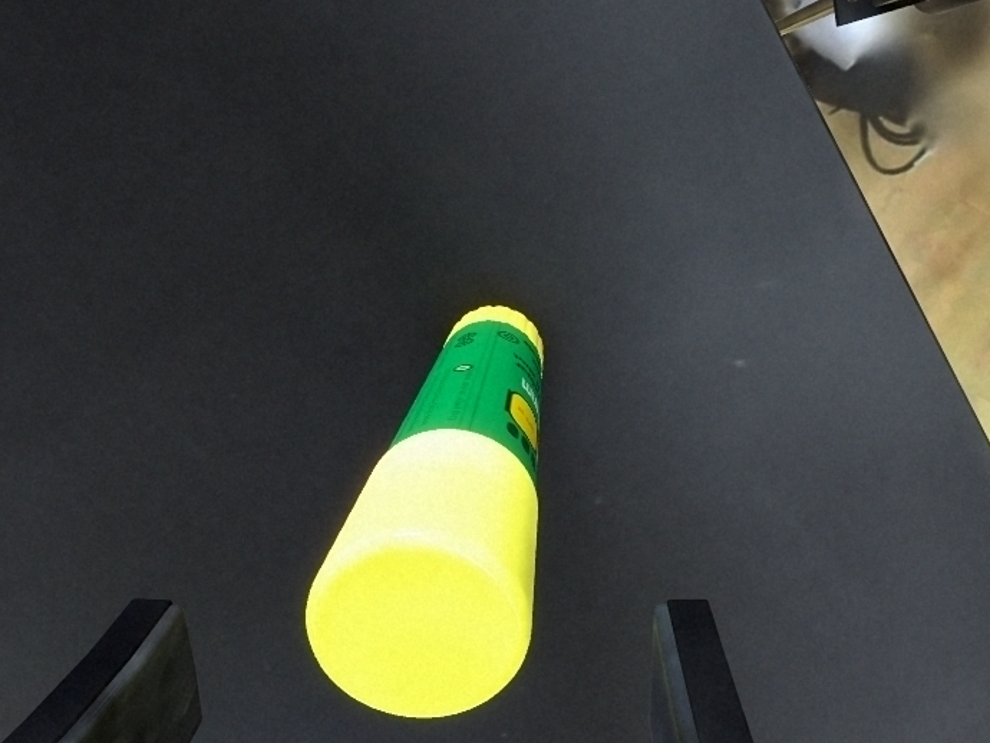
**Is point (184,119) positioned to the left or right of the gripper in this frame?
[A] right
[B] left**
B

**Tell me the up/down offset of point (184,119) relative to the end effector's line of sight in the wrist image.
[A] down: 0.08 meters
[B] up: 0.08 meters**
B

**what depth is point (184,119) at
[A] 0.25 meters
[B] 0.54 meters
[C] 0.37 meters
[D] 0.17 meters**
D

